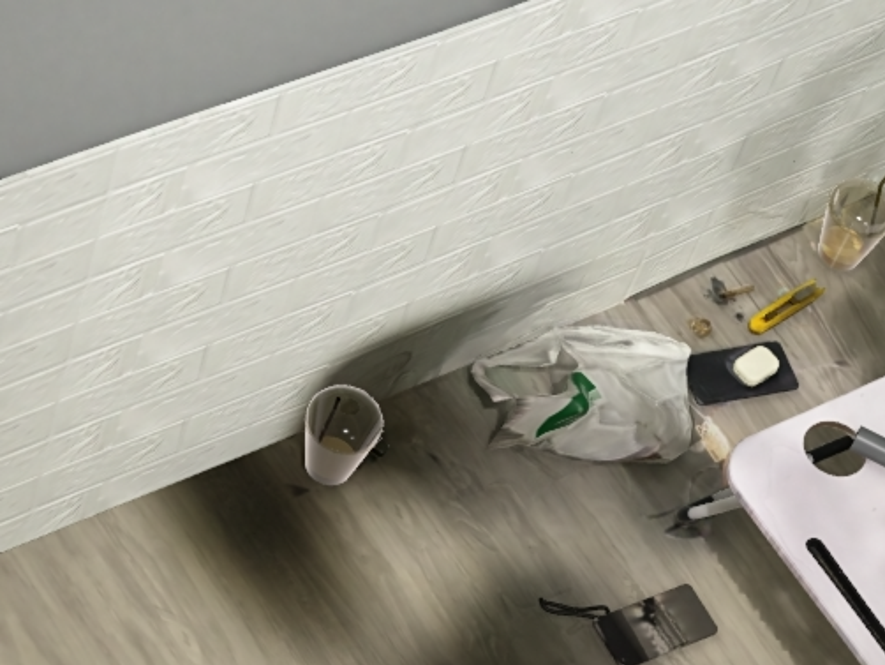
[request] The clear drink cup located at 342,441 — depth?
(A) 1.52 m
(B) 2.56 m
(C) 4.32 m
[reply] C
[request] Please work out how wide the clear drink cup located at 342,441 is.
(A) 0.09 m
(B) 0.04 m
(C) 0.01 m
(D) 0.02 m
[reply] A
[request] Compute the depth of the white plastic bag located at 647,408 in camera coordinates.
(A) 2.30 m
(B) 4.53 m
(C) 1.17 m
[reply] B
